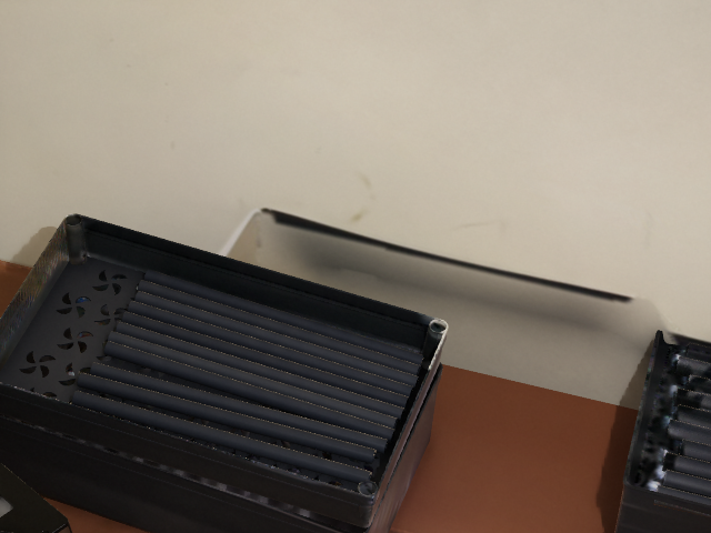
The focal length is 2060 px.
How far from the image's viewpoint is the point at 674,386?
1.760 metres

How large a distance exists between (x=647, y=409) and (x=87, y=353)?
47.6 cm

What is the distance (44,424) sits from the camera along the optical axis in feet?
5.527

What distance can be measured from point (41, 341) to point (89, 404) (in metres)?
0.090

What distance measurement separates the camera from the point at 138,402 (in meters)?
1.706

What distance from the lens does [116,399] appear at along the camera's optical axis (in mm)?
1712

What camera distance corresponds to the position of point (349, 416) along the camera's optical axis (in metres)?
1.694

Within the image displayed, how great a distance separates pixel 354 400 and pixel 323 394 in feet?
0.088

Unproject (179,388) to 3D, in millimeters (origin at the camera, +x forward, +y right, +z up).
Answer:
(1706, -146, -101)

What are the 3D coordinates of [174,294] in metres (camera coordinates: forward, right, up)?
(1.778, -0.156, -0.024)

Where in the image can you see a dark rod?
(248, 390)

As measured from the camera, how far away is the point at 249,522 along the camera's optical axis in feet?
5.501

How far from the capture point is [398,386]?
1719 mm

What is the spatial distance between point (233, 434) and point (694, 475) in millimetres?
379

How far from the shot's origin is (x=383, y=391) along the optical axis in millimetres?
1715
